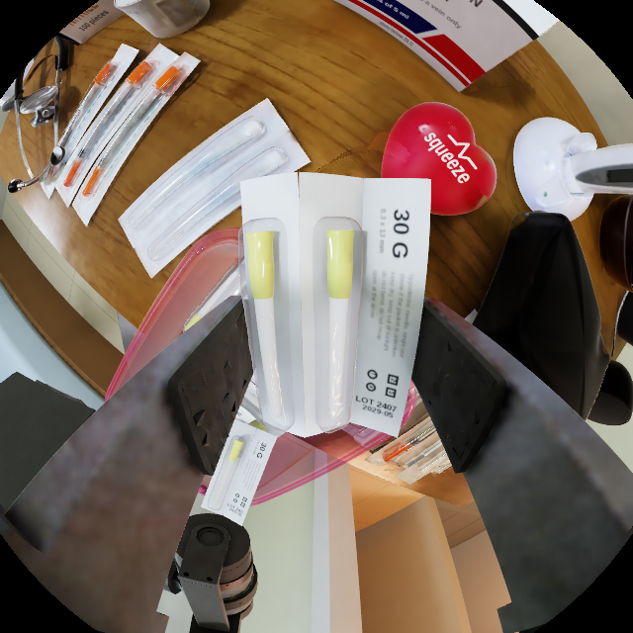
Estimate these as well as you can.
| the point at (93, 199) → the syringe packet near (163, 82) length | 10.9 centimeters |
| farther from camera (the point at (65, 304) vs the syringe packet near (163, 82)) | The point at (65, 304) |
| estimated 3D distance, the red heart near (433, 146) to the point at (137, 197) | 19.7 centimeters |
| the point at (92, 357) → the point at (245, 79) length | 153.7 centimeters |
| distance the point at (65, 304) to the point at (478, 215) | 190.9 centimeters |
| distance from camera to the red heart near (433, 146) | 10.2 centimeters |
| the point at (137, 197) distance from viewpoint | 15.2 centimeters |
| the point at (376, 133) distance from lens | 13.8 centimeters |
